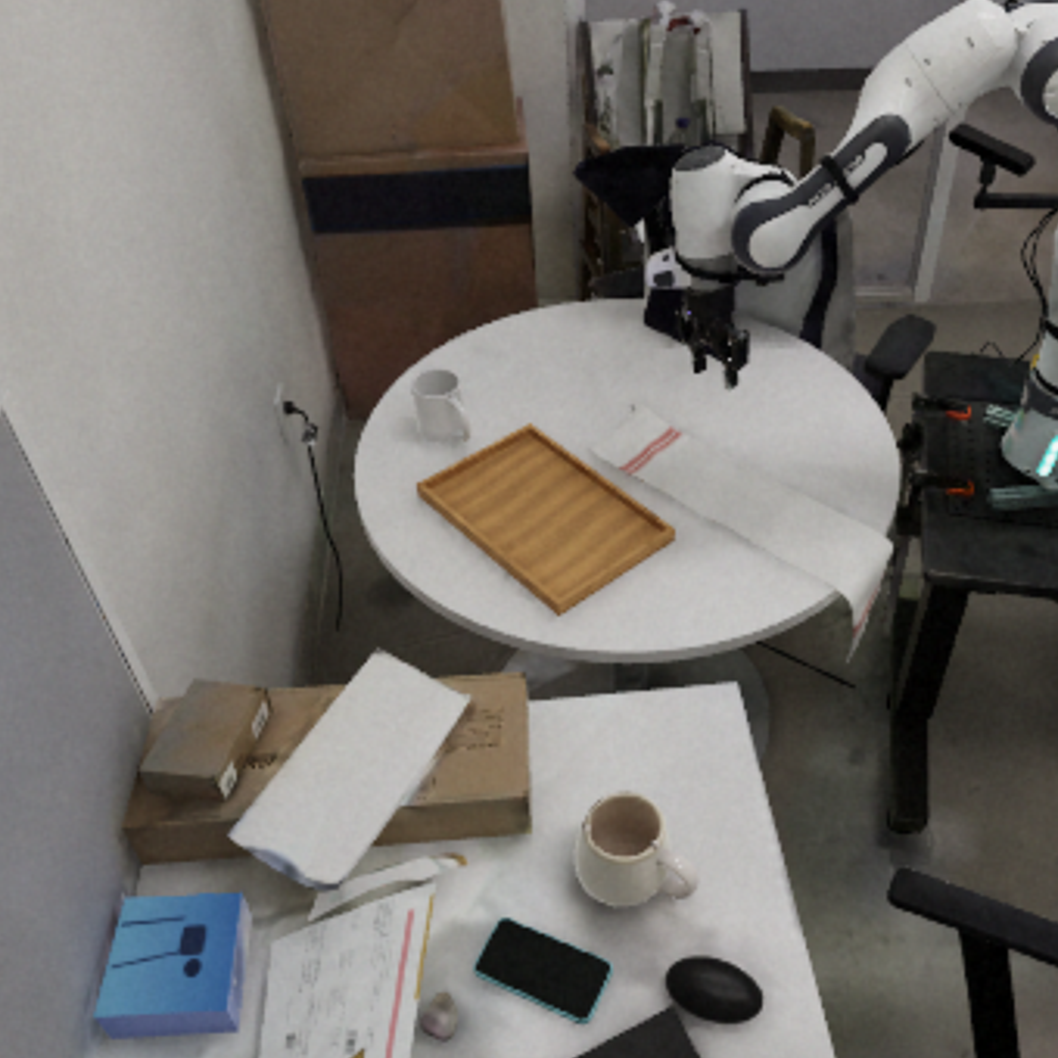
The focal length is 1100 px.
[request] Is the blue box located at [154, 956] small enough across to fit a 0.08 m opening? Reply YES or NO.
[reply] NO.
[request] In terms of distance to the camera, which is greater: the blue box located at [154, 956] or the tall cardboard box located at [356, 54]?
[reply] The tall cardboard box.
